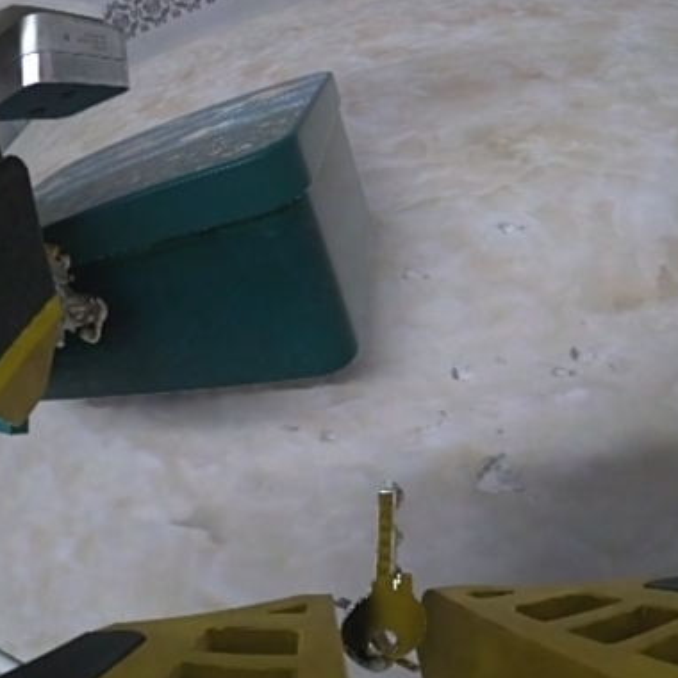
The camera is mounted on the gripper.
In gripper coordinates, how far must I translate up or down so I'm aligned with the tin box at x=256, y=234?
up by 2.8 in
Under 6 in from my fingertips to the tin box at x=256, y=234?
yep
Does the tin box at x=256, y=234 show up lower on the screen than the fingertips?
nope
